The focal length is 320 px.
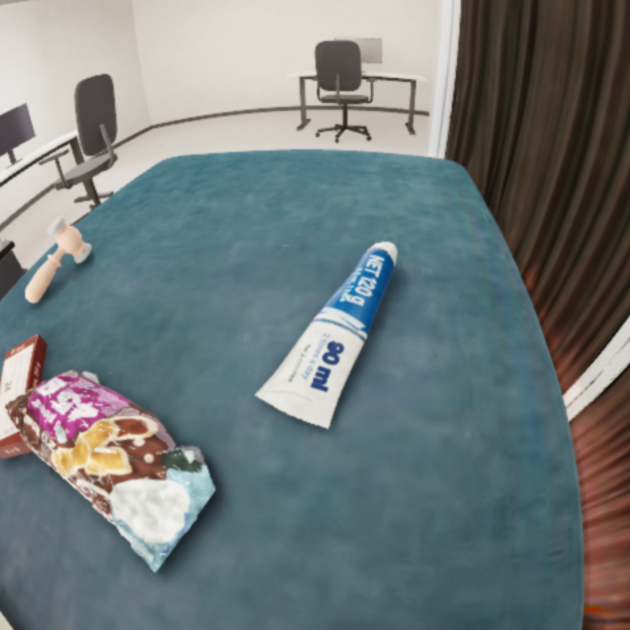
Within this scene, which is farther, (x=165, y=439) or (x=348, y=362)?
(x=348, y=362)

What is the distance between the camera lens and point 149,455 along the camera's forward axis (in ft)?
0.555

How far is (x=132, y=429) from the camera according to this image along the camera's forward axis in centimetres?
17.7

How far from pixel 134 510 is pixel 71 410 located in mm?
89

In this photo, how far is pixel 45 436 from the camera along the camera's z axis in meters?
0.162

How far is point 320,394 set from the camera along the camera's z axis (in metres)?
0.209

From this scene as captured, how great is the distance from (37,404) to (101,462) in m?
0.085

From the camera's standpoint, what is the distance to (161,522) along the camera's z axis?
143 mm

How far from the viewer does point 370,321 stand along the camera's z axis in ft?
0.801

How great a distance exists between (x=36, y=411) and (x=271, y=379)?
195 mm

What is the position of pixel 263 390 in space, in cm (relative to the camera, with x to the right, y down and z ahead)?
(-3.6, 5.3, 21.7)

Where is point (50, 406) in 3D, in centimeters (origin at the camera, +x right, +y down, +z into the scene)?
(-20.0, 6.9, 17.5)

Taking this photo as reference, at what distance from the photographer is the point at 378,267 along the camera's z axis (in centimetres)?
27.0

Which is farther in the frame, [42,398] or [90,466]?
[42,398]

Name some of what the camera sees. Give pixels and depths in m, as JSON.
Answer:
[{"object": "toy hammer", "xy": [58, 227], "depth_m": 0.311}]

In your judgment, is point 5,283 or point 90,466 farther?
point 5,283

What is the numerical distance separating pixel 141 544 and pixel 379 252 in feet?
0.954

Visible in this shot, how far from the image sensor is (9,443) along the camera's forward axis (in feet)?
0.528
